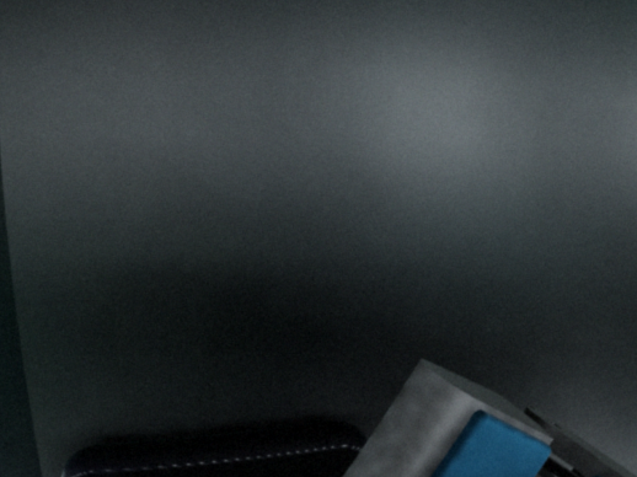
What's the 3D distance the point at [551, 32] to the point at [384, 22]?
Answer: That's roughly 0.045 m.
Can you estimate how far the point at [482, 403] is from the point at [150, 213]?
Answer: Looks like 0.081 m.
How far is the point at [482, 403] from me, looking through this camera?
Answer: I'd say 0.087 m.
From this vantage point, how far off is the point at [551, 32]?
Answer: 0.138 m.
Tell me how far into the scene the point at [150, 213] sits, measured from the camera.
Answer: Depth: 0.129 m.
